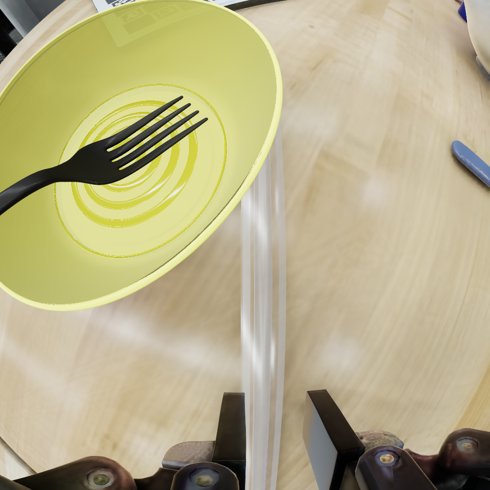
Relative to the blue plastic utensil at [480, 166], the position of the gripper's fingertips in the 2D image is lower.
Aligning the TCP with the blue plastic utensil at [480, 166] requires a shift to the right.
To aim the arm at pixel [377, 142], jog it 5.5 cm to the right and 11.4 cm up.
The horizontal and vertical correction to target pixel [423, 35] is 14.7 cm to the right and 24.9 cm up.
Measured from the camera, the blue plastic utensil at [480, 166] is 9.8 cm away.
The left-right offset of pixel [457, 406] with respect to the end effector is 11.4 cm to the right.
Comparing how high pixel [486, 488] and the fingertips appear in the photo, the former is lower.
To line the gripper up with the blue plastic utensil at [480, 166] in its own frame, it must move 11.1 cm up.
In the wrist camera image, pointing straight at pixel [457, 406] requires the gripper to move down.
